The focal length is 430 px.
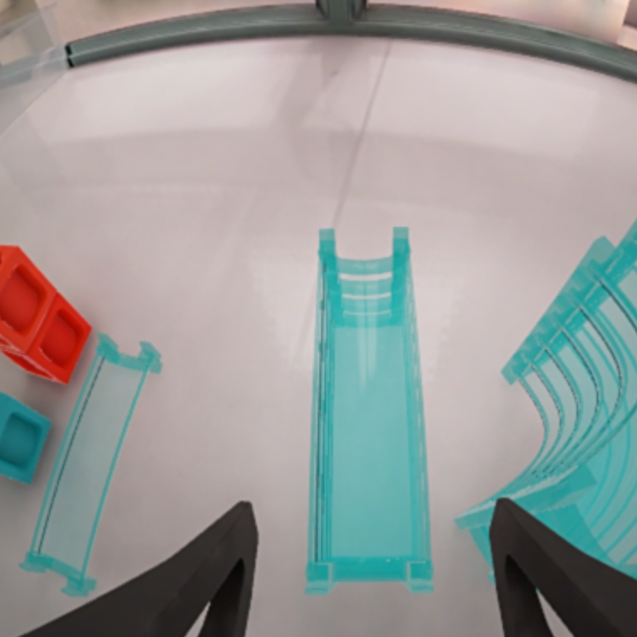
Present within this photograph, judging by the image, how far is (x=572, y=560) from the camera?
59mm

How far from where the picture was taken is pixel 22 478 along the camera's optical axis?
8.14 inches

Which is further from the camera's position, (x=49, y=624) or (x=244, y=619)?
(x=244, y=619)

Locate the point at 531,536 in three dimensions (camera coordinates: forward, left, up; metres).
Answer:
(0.071, -0.042, -0.044)

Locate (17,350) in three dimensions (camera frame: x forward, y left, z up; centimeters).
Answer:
(20.8, 17.4, -1.7)

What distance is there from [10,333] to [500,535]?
0.24 meters

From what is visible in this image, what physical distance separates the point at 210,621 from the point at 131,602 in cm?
3.7

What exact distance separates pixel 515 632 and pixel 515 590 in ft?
0.03

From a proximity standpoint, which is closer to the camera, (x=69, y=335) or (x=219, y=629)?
(x=219, y=629)

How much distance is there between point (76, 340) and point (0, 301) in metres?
0.07

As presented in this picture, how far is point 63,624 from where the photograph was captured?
0.146 feet

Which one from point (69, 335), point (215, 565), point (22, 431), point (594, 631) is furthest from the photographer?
point (69, 335)

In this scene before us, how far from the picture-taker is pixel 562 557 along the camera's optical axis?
61 mm

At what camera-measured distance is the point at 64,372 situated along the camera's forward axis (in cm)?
24.3

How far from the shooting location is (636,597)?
43mm

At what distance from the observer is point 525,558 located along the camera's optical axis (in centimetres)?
7.3

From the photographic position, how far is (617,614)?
0.04m

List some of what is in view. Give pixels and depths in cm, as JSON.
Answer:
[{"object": "orange-red cube", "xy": [66, 326], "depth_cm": 24.9}]
